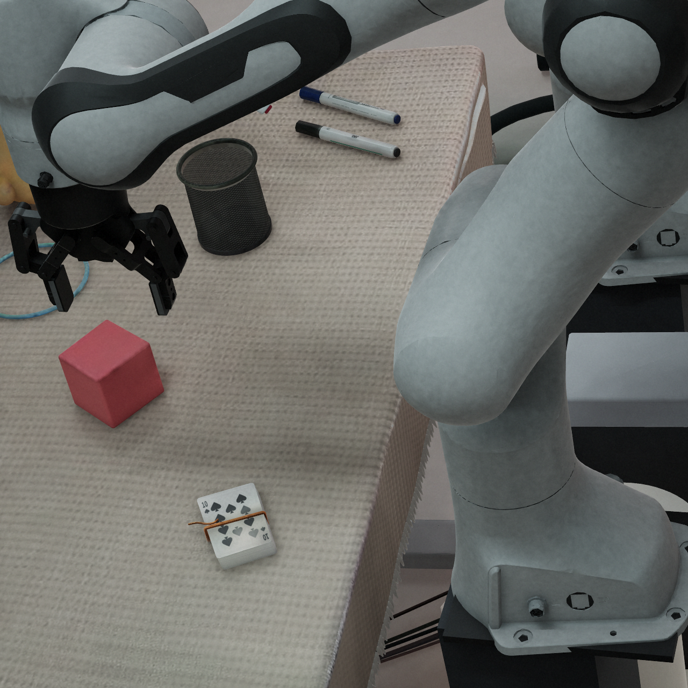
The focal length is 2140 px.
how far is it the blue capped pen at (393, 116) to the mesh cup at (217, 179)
0.8 feet
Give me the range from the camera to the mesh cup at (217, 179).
7.9 feet
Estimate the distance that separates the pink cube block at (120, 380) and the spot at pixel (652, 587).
2.0 feet
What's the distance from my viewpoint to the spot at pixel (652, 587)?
6.0 feet
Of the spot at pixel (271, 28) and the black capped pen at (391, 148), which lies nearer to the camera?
the spot at pixel (271, 28)
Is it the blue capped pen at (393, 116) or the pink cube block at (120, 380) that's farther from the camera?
the blue capped pen
